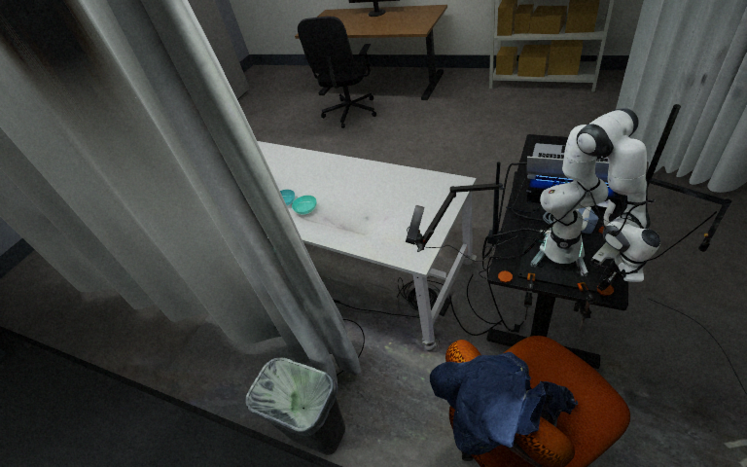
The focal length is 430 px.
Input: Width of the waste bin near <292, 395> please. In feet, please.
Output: ~1.7 ft.
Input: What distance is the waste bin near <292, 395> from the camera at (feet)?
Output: ~7.1 ft.
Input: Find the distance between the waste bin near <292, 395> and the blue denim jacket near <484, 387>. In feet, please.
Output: ~3.9 ft.
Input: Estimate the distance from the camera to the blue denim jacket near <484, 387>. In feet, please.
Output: ~4.3 ft.
